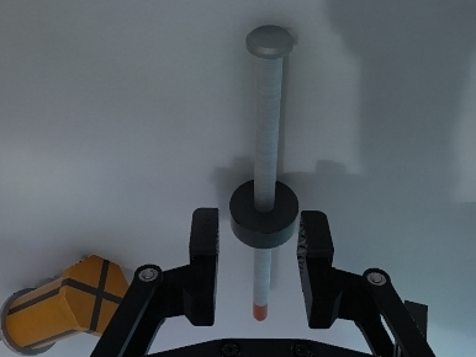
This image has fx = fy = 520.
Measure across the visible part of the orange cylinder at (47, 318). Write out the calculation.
Real size ≈ 7.9 cm
Endpoints: (2, 341), (126, 280)
Size in the image = sqrt((126 - 2)^2 + (341 - 280)^2) = 138 px
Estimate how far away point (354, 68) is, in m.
0.168
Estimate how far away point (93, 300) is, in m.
0.266
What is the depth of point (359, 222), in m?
0.247
